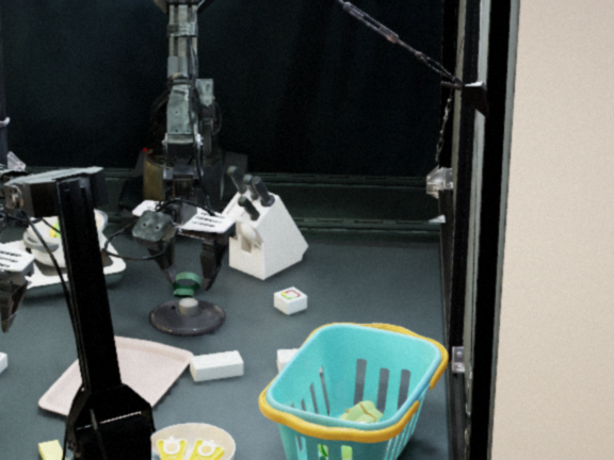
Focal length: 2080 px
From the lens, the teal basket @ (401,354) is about 2.80m away.
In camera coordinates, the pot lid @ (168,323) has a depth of 3.06m.
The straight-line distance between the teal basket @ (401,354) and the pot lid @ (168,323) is 0.42m.
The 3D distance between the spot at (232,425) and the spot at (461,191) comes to 0.44m.
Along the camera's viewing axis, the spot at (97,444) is 2.46m out.
